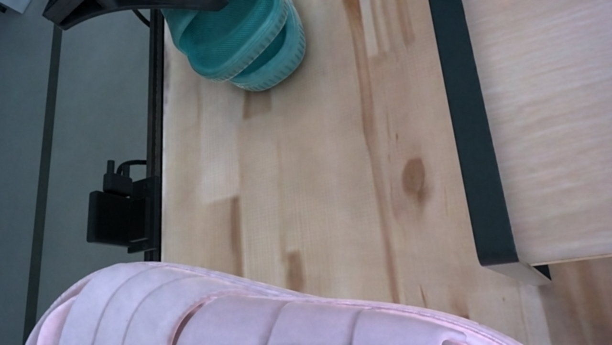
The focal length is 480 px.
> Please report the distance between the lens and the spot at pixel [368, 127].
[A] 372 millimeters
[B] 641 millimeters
A
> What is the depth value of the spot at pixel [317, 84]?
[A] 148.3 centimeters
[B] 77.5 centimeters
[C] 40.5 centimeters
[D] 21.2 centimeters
C
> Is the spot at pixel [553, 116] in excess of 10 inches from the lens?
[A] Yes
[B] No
B
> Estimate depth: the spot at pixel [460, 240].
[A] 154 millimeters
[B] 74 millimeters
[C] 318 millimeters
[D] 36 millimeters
C
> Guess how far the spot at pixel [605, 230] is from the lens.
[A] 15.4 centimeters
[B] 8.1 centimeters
A
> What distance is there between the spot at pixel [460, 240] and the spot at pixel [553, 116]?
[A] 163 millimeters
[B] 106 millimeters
A
